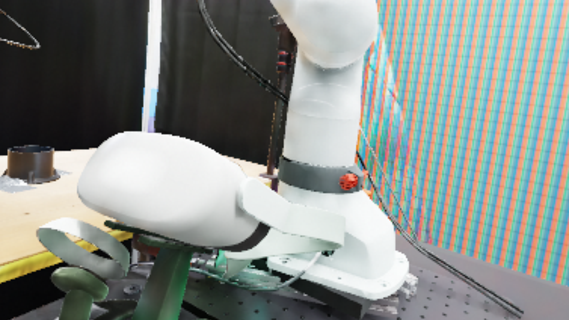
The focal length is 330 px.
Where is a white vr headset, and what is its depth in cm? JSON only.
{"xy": [183, 203], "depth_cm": 26.7}
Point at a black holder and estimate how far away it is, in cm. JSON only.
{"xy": [26, 157], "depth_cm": 71.4}
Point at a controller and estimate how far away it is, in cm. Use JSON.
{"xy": [80, 298], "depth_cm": 31.6}
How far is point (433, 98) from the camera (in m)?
1.201
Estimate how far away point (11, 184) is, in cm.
69.6
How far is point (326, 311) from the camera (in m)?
0.428
